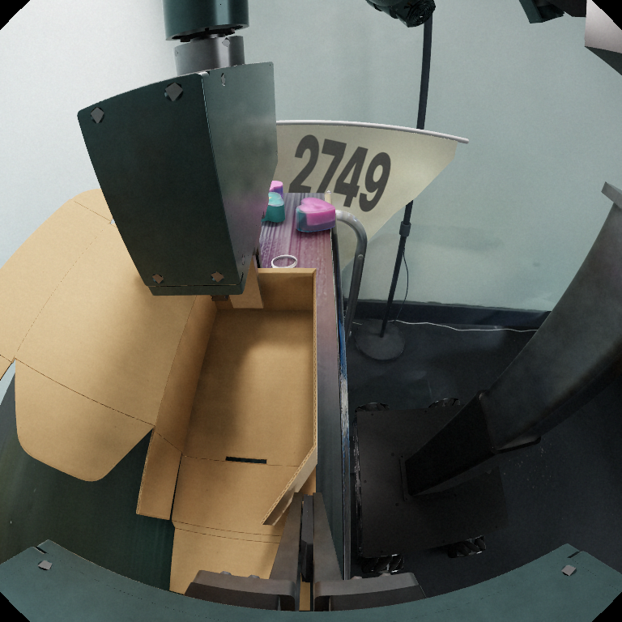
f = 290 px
camera-nearest of pixel (225,406) and the black floor stand at pixel (391,342) ... Pixel (225,406).
pixel (279,359) observed depth ... 0.202 m.
the black floor stand at pixel (391,342) ↔ the pink heart candle at pixel (311,216) distance ... 1.360 m.
sensor-to-pixel (217,60) distance ... 0.087 m.
further back: the pink heart candle at pixel (311,216) or pixel (463,550) ... Pixel (463,550).
3D dist pixel (311,249) to pixel (279,359) ... 0.141 m.
pixel (225,492) z distance from camera ... 0.138 m.
depth to pixel (311,249) ... 0.300 m.
